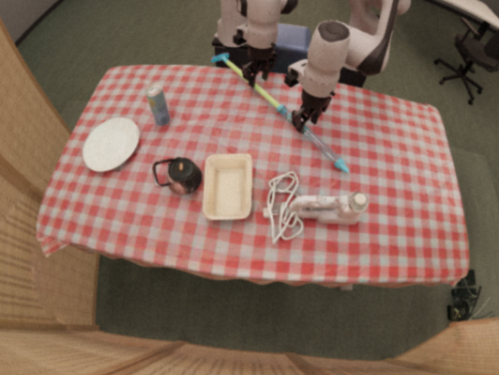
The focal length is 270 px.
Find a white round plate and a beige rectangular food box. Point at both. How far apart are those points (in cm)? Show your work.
White round plate: pixel (109, 139), depth ~ 76.3 cm
Beige rectangular food box: pixel (235, 176), depth ~ 75.2 cm
Difference in the image plane ~ 44.8 cm
Depth difference = 76.3 - 75.2 = 1.1 cm
Total distance = sqrt(difference in the image plane**2 + depth difference**2) = sqrt(44.8**2 + 1.1**2) = 44.8 cm
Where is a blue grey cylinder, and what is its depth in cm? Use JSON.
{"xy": [156, 107], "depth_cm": 72.5}
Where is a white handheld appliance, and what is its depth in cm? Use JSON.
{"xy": [345, 210], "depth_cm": 65.5}
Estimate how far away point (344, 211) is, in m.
0.658
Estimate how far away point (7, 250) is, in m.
0.580
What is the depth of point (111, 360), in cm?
54.2
